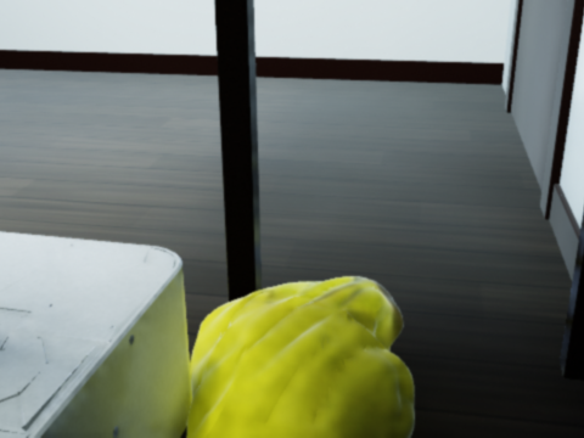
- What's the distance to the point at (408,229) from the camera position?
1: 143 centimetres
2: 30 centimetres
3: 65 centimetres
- 1
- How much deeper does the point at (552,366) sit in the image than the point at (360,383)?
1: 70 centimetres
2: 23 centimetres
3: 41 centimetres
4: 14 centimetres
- 2
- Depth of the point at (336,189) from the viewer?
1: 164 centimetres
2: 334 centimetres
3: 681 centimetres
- 1
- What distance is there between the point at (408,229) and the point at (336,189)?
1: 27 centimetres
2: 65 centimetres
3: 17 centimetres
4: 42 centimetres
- 1
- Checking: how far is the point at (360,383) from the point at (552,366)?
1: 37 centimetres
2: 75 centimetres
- 1
